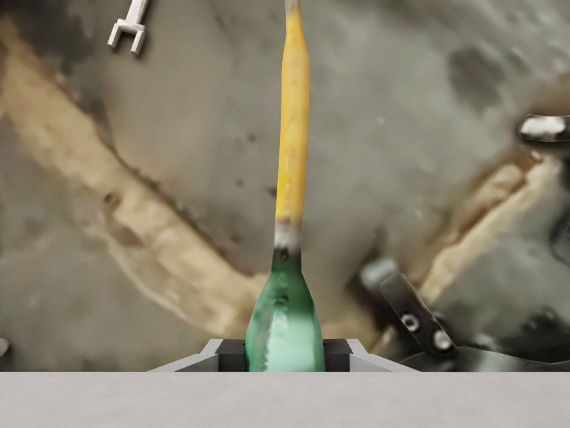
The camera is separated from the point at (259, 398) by 0.054 m.
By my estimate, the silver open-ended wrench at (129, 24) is 0.179 m from the camera.
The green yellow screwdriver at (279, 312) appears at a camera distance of 0.096 m.
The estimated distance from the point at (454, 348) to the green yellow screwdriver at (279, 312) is 0.100 m.
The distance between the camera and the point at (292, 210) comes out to 0.101 m.
